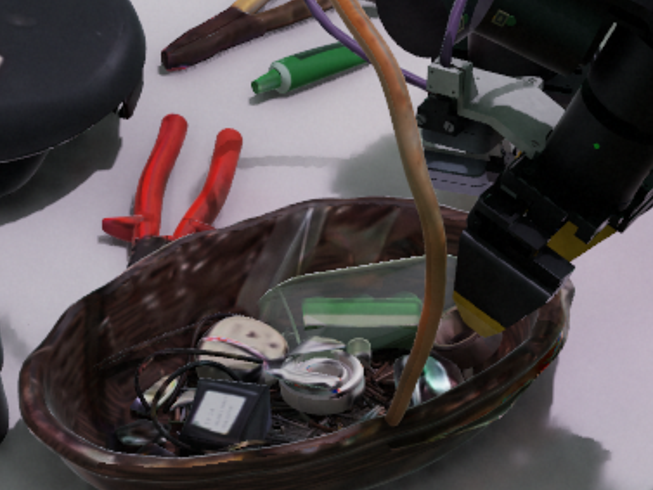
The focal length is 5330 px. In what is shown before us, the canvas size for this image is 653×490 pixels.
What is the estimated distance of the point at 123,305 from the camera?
311.1cm

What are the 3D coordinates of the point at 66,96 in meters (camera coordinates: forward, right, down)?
(3.267, -0.159, -0.091)

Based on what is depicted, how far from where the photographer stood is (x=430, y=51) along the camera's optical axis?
10.299 feet

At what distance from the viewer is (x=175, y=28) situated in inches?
136.51

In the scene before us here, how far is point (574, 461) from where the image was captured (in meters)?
3.064

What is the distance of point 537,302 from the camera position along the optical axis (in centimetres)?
289.0

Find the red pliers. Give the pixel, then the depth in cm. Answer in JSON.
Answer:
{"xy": [161, 161], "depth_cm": 330.2}

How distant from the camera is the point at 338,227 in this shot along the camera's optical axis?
10.362ft

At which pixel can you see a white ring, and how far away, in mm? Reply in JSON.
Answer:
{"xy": [319, 380], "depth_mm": 3072}

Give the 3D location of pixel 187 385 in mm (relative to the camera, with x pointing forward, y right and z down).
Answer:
(3115, -81, 82)

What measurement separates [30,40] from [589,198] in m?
0.516

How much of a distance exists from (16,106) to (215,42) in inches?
8.69

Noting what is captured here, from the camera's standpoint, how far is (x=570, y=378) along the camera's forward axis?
10.275 ft

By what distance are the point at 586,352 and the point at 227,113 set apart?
0.347 metres

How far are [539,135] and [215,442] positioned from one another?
264mm

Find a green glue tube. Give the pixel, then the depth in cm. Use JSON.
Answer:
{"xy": [291, 75], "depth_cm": 338.7}

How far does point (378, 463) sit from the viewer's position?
3.009 meters

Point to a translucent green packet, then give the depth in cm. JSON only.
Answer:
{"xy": [355, 321], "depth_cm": 311.4}
